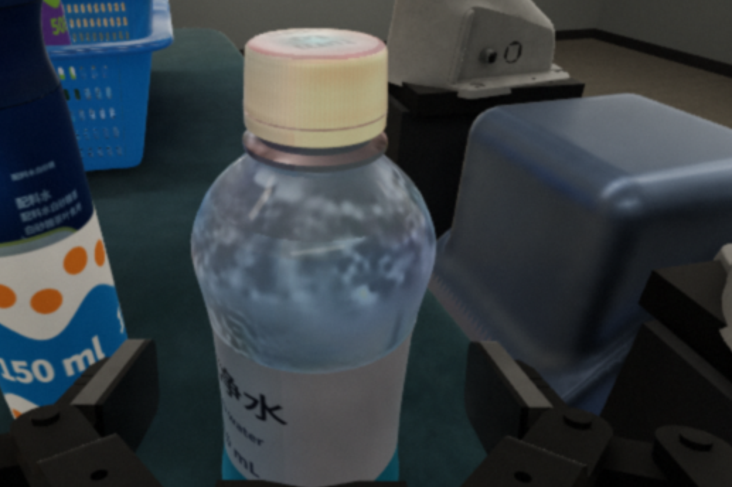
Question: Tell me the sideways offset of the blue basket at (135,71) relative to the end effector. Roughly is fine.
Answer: left: 13 centimeters

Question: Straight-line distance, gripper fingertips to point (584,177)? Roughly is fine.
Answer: 33 centimeters

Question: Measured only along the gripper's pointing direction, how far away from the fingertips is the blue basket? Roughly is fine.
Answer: 28 centimeters

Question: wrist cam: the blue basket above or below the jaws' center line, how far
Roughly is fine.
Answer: up: 10 centimeters

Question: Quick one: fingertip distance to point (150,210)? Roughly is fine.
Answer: 27 centimeters

